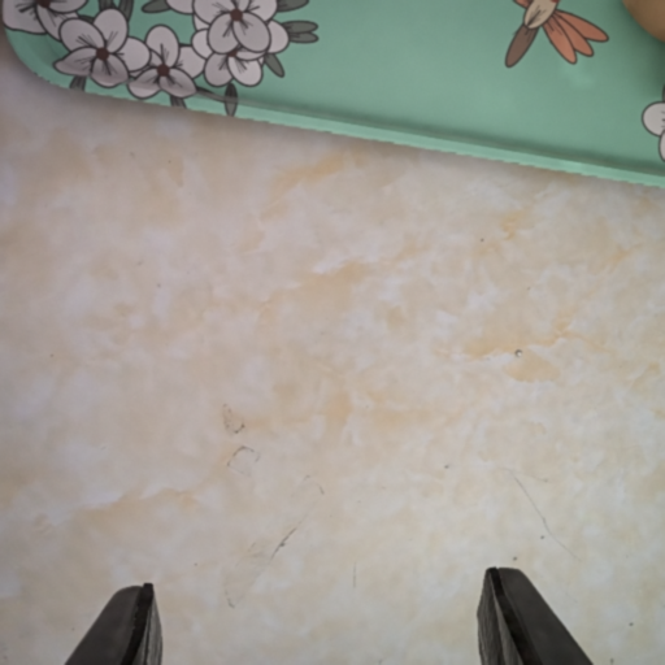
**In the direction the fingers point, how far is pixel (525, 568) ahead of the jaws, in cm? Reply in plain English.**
Measured along the approach axis, the fingertips are short of pixel (525, 568) by 15.8 centimetres.

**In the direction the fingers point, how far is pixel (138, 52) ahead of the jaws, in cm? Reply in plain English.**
Measured along the approach axis, the fingertips are short of pixel (138, 52) by 25.6 centimetres.

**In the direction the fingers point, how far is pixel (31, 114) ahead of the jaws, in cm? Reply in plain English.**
Measured along the approach axis, the fingertips are short of pixel (31, 114) by 24.0 centimetres.

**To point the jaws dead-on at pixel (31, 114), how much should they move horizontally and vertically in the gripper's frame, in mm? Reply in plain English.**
To center pixel (31, 114) on the tool axis, the gripper moves 123 millimetres left and 20 millimetres up.

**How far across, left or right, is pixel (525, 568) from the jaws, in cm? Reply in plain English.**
To line the gripper up with pixel (525, 568), it needs to move 10.4 centimetres right.

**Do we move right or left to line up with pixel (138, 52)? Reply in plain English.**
Relative to the end effector, pixel (138, 52) falls on the left.

